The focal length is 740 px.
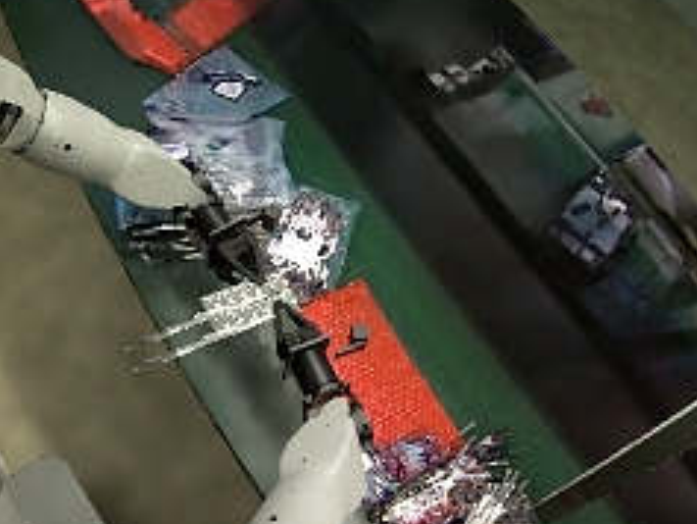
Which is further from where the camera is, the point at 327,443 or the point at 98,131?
the point at 98,131

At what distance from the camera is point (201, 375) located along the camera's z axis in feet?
3.880

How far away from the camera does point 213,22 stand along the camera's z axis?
160.4 cm

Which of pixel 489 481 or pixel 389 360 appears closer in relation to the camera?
pixel 489 481

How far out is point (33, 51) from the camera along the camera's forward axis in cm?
147.8

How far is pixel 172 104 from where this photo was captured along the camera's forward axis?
145.9 cm

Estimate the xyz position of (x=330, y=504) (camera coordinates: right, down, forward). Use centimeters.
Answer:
(-2.6, 27.9, 82.4)

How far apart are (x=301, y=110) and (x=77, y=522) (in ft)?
3.259

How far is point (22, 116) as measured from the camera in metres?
0.896

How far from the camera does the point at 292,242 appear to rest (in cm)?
133.0

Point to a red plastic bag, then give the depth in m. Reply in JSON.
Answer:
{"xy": [204, 4], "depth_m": 1.632}

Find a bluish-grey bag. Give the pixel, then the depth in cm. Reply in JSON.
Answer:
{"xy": [207, 92], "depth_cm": 148.8}

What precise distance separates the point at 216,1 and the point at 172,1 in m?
0.104

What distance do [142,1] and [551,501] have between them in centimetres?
137.2

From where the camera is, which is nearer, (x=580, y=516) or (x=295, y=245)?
(x=580, y=516)

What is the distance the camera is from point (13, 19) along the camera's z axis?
151.8 cm

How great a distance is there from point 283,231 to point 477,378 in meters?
0.436

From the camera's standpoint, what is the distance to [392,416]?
1199 mm

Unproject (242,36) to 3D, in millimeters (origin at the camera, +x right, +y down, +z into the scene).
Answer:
(-249, -502, 1606)
